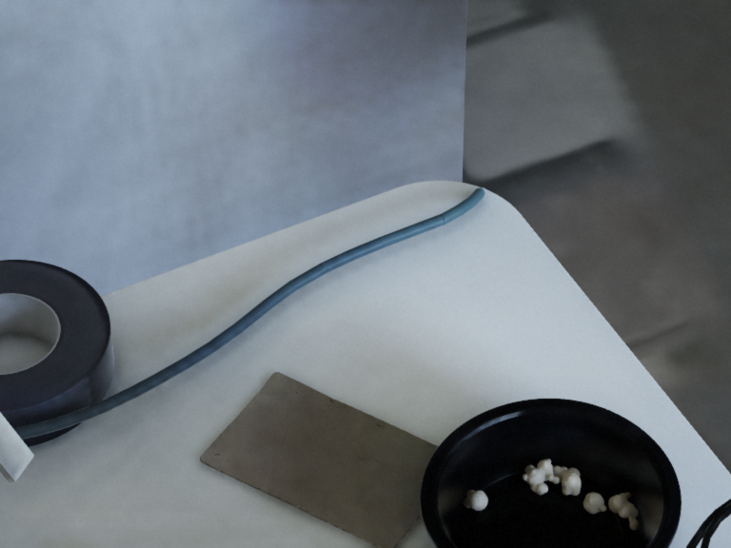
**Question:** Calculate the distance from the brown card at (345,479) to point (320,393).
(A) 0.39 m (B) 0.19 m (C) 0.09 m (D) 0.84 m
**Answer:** C

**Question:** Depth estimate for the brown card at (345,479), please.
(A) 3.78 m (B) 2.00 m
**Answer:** B

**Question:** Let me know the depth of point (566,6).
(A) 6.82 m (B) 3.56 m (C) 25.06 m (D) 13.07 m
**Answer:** B

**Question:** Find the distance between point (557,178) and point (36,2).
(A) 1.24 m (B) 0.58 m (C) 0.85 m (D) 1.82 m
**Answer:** C

